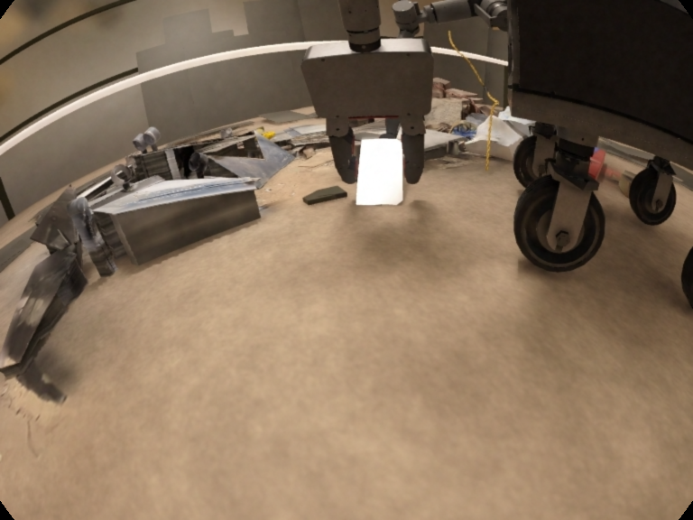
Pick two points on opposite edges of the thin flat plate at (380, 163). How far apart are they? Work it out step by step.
Physical size ≈ 9.7 cm
Opposite edges: (359, 172), (402, 172)
Apparent size = 402 − 359 = 43 px
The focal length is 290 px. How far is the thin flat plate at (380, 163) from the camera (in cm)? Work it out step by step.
Depth = focal length × physical size ÷ apparent size = 290 × 9.7 ÷ 43 = 65.4 cm
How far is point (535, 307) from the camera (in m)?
0.32
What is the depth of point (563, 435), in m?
0.18
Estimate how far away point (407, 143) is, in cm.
45.8
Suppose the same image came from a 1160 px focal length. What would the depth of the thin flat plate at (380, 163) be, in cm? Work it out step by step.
Depth = focal length × physical size ÷ apparent size = 1160 × 9.7 ÷ 43 = 261.7 cm
